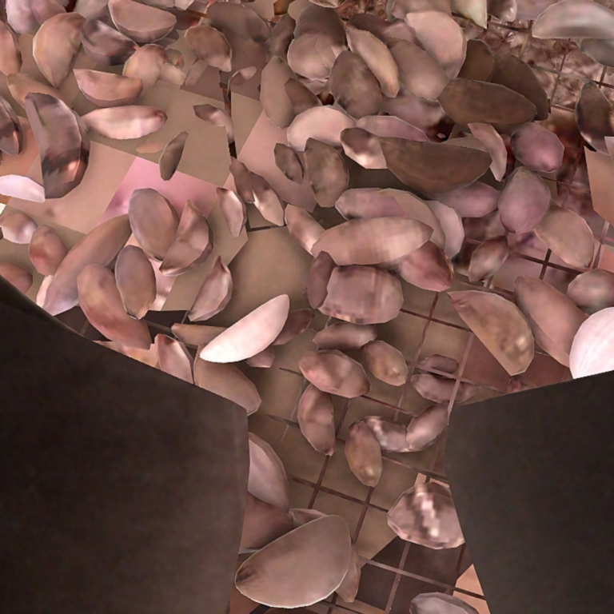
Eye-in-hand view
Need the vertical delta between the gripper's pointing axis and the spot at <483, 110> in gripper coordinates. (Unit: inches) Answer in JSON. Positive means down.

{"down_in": -1.3}

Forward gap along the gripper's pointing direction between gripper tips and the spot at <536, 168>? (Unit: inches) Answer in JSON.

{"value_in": 3.1}

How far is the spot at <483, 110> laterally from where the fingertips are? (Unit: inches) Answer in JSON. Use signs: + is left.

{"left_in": -1.5}

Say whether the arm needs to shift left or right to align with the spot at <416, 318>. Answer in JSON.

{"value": "right"}

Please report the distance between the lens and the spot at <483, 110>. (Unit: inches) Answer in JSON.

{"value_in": 6.0}

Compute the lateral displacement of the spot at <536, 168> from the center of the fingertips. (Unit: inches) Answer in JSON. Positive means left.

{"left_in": -2.1}

